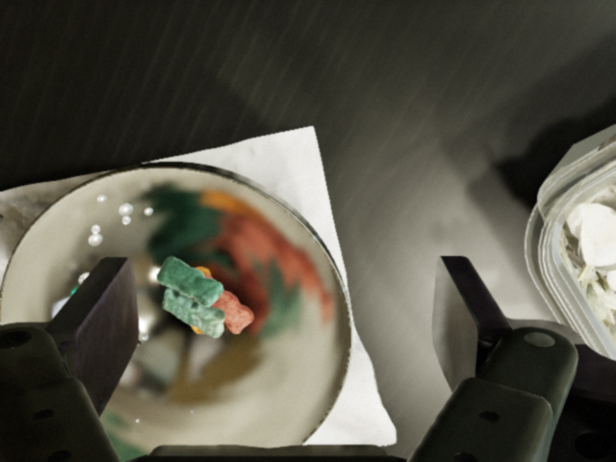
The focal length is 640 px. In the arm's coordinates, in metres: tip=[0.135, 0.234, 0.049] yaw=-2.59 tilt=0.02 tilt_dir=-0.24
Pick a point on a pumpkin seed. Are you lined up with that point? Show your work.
Pumpkin seed: pixel (604, 257)
Going straight down, the gripper lands at: (294, 217)
Error right in the picture ≈ 0.114 m
Error up in the picture ≈ -0.022 m
Picture right, in the arm's axes = (cos(yaw), sin(yaw)) = (cos(-2.59), sin(-2.59)) = (-0.852, -0.524)
Picture up, in the arm's axes = (-sin(yaw), cos(yaw)) = (0.524, -0.852)
Move = error right × picture right + error up × picture up = 0.114 × (-0.852, -0.524) + (-0.022) × (0.524, -0.852) = (-0.109, -0.041) m
Goal = tip + move = (0.135, 0.234) + (-0.109, -0.041) = (0.026, 0.193) m
Length of the move = √((-0.109)² + (-0.041)²) = 0.116 m
Lined up (within 0.02 m)? 0.116 ≥ 0.02, so no
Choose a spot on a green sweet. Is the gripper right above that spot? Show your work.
Green sweet: pixel (211, 293)
Going straight down, the gripper lands at: (294, 217)
Error right in the picture ≈ -0.034 m
Error up in the picture ≈ -0.042 m
Picture right, in the arm's axes = (cos(yaw), sin(yaw)) = (cos(-2.59), sin(-2.59)) = (-0.852, -0.524)
Picture up, in the arm's axes = (-sin(yaw), cos(yaw)) = (0.524, -0.852)
Move = error right × picture right + error up × picture up = -0.034 × (-0.852, -0.524) + (-0.042) × (0.524, -0.852) = (0.007, 0.054) m
Goal = tip + move = (0.135, 0.234) + (0.007, 0.054) = (0.142, 0.288) m
Length of the move = √(0.007² + 0.054²) = 0.054 m
Lined up (within 0.02 m)? 0.054 ≥ 0.02, so no
